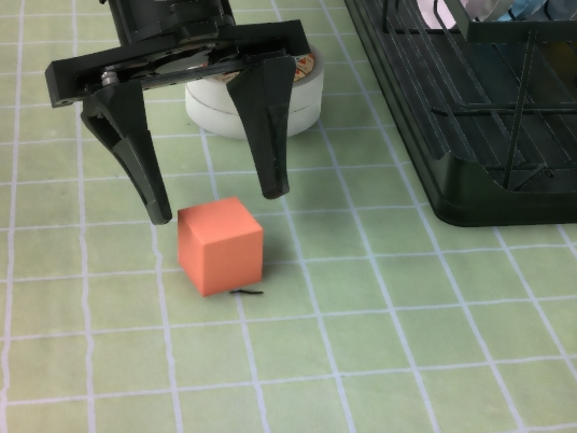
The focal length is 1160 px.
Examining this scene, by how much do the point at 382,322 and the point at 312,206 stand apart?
0.11 metres

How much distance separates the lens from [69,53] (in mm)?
837

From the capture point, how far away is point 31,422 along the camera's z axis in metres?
0.53

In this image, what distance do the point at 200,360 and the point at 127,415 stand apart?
5.0 centimetres

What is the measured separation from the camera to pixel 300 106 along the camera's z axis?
74.6cm

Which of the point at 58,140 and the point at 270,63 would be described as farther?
the point at 58,140

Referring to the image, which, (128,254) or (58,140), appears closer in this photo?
(128,254)

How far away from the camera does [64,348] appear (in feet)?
1.88

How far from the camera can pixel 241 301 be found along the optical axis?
61.0 cm

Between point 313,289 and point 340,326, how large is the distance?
33 millimetres

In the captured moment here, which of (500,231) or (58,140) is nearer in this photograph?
(500,231)

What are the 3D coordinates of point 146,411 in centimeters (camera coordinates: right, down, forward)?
(-6.6, 9.1, 53.8)

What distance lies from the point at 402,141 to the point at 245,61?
0.16 m

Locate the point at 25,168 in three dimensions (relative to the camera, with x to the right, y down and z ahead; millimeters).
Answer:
(-160, -29, 707)

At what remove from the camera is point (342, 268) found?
636 millimetres

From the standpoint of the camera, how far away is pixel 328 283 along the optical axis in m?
0.62

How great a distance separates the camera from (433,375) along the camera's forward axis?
0.57m
